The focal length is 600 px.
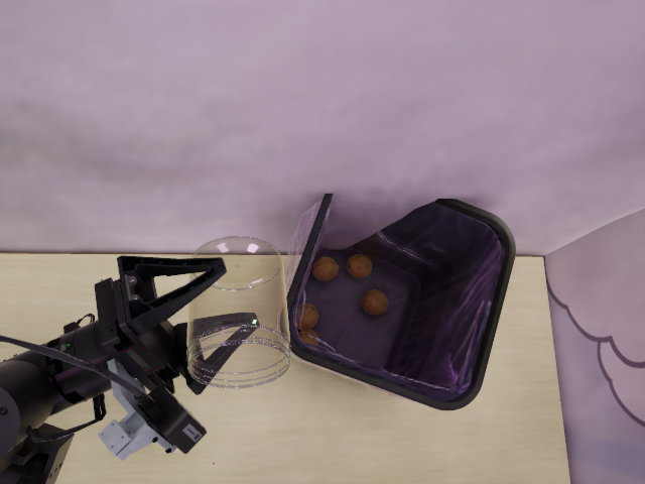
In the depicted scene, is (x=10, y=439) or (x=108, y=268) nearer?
(x=10, y=439)

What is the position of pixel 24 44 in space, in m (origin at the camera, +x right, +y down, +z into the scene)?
(-0.173, -0.114, 0.349)

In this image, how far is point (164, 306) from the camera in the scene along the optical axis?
444 millimetres

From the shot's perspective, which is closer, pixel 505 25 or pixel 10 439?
pixel 505 25

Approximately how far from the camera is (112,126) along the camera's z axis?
17.71 inches

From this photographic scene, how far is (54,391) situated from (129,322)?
0.101m

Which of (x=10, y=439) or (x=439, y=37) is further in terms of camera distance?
(x=10, y=439)

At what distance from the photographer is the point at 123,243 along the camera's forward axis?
2.641 ft

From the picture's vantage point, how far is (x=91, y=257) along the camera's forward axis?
0.844 m

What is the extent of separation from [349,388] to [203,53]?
0.604 meters

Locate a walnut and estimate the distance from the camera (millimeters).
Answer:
(326,273), 850 millimeters

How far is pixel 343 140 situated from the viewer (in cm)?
49.8

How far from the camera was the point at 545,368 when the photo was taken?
2.999 ft

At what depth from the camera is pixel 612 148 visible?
548mm

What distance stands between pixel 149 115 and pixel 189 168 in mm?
109

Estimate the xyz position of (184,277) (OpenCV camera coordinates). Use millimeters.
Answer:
(-196, 51, 858)

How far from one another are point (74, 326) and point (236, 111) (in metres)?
0.229

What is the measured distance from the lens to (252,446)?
818 mm
